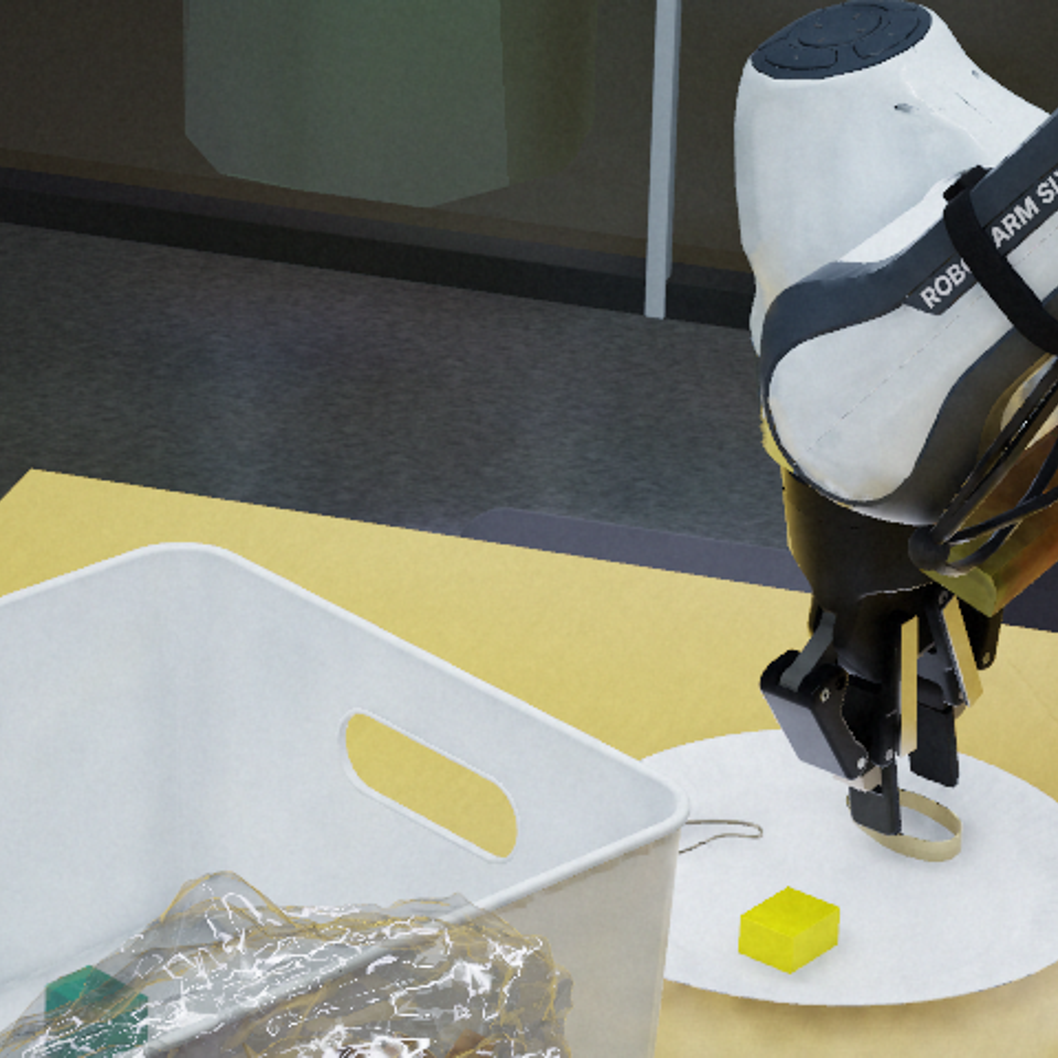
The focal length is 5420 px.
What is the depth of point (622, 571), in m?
2.437
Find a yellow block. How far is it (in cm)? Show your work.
Location: (783, 944)
Endpoints: (744, 912), (832, 947)
Apparent span = sqrt((832 - 744)**2 + (947 - 912)**2) = 95 px
Actual span ~ 3.8 cm
Distance from the camera = focal length * actual span / apparent span = 5420 * 3.8 / 95 = 216.8 cm
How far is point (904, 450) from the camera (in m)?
1.908
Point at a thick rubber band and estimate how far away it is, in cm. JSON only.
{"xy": [953, 823], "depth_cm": 220.6}
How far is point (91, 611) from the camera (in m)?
2.050
